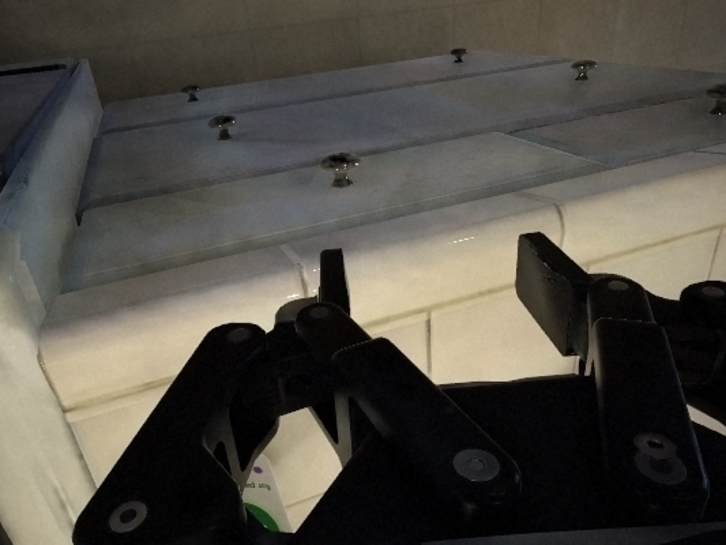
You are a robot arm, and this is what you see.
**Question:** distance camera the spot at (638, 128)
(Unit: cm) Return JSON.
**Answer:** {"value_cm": 48.5}

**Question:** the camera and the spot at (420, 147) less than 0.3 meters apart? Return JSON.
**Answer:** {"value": false}

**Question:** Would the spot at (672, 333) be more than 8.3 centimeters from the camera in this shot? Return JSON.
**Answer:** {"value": true}

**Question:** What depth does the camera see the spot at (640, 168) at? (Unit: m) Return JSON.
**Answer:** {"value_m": 0.371}

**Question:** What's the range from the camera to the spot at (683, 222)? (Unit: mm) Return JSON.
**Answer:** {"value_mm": 353}

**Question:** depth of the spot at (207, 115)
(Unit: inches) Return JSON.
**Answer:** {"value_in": 28.2}

